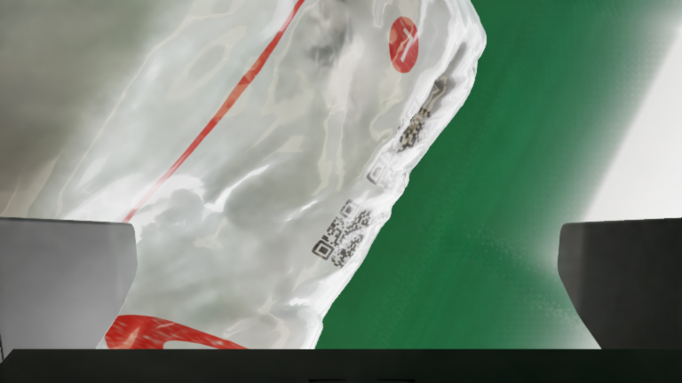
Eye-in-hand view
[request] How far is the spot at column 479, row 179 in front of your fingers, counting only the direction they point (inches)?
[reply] 11.2 in
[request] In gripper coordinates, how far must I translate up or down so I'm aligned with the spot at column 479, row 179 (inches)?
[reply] 2.6 in down
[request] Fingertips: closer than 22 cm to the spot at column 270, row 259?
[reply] Yes
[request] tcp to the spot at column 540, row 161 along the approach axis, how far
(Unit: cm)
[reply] 31.5 cm
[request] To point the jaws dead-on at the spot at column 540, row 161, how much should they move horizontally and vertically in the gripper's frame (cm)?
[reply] 12.5 cm to the right, then 6.3 cm down
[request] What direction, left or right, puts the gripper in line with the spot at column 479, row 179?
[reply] Right
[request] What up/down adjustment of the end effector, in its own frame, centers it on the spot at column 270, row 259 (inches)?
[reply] 2.2 in down
